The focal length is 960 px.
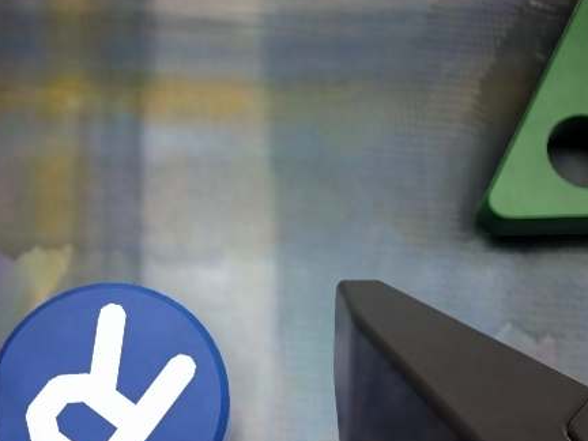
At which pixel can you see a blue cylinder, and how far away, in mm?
[93, 381], 110 mm

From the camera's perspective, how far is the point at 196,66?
15.7cm

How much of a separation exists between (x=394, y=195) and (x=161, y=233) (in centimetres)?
3.7

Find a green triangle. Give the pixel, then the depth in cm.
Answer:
[523,183], 14.3 cm

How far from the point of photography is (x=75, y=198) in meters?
0.15

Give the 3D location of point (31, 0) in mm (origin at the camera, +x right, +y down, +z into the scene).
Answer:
(-45, -37, 160)

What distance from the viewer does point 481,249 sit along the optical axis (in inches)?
5.85

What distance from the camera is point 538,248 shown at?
14.9 cm

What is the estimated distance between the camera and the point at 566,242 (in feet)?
0.49

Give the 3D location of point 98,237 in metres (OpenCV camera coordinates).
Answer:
(-0.030, 0.003, 0.146)

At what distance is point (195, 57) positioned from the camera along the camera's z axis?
158mm

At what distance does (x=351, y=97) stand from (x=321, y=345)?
0.137 feet

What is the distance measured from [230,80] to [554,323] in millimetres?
64

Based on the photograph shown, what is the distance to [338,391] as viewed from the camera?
0.09 m

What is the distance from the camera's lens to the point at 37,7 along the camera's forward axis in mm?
160

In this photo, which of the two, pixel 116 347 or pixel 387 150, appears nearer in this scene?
pixel 116 347

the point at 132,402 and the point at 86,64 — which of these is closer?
the point at 132,402

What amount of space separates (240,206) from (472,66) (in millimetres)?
46
